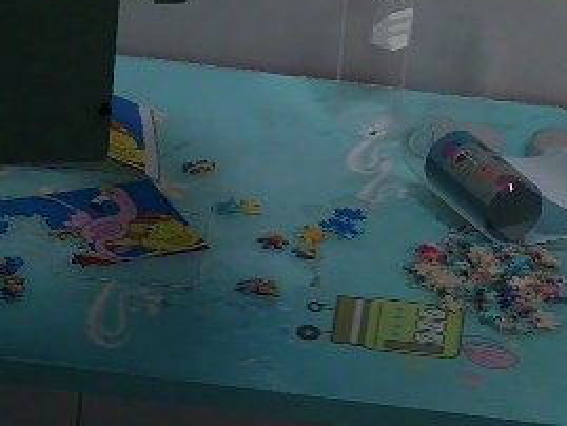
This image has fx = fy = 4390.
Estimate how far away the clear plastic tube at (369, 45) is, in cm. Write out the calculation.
Physical size: about 4.6 cm
Endpoints: (341, 43), (406, 49)
Size in pixels = sqrt((406 - 341)^2 + (49 - 43)^2) = 65 px
Distance from the camera = focal length * physical size / size in pixels = 4390 * 4.6 / 65 = 310.7 cm
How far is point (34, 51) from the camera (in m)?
2.43
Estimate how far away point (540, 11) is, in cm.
318.7
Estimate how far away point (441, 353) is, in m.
2.87
